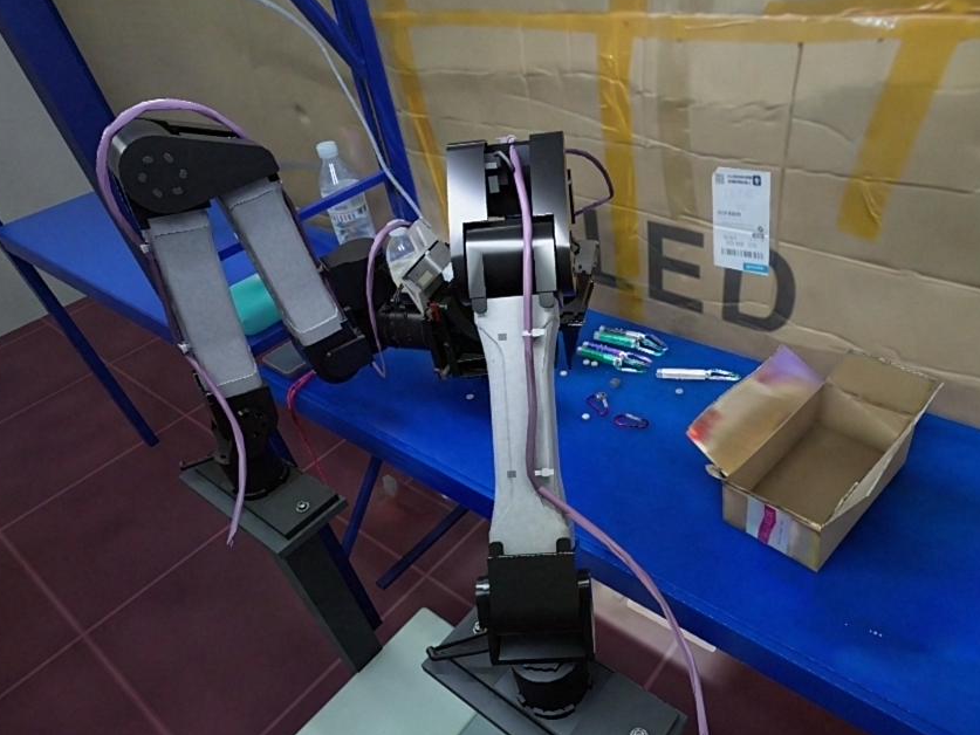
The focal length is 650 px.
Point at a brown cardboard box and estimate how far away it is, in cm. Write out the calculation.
Pixel: (806, 428)
Opposite edges: (732, 525), (869, 353)
Size in the image = √((869 - 732)² + (525 - 353)²) = 220 px
Actual size ≈ 24.1 cm
Depth = focal length × actual size / size in the image = 650 × 24.1 / 220 = 71.2 cm
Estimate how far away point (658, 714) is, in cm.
53.5
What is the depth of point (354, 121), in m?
1.13
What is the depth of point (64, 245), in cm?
148.3
